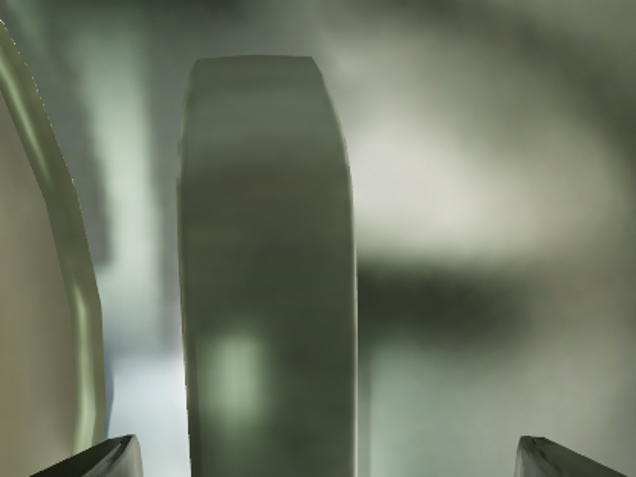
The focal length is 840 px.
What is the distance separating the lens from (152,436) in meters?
0.129

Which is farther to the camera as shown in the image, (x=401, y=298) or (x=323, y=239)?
(x=401, y=298)

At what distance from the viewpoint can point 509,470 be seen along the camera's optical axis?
138 millimetres

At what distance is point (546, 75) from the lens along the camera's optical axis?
0.117 metres

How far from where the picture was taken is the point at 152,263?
0.392ft

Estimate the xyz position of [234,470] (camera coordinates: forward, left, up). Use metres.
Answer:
(0.088, 0.009, -0.024)

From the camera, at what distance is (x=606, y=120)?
12.0 cm

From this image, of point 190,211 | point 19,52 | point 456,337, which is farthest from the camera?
point 456,337

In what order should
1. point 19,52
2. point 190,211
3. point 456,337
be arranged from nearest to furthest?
point 190,211
point 19,52
point 456,337

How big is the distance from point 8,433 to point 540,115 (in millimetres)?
82

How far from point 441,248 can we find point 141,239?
4.3cm

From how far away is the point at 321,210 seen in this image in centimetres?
8.4

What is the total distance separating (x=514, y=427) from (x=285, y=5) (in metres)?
0.075

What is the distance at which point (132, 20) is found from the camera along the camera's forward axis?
0.358 feet

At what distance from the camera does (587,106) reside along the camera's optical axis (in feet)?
0.392

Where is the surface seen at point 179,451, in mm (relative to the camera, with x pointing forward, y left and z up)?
(130, 21, -33)

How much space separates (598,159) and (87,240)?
0.074 meters

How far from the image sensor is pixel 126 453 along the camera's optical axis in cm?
8.5

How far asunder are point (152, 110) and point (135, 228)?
0.017 m

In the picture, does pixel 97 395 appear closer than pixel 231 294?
No

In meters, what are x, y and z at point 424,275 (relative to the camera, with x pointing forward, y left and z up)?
(0.125, -0.016, -0.006)

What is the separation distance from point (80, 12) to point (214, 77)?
0.069ft

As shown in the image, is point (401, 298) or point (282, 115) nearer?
point (282, 115)
